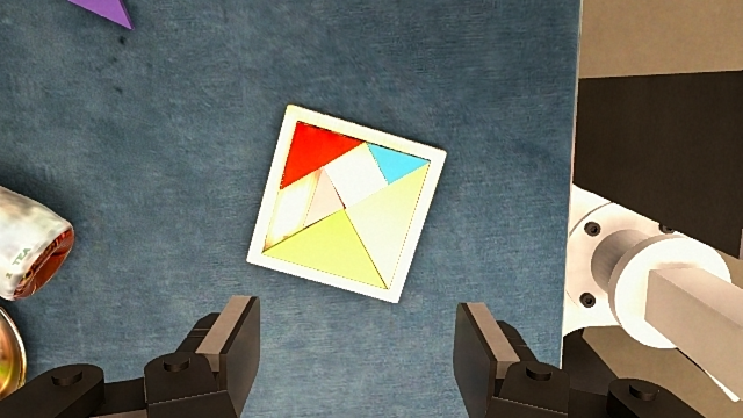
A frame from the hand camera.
Jaw opening for the tangram tray? Measure in millimeters. Just the number. 115
Quick one: depth of the tangram tray? Measure in millimeters. Just the number. 404
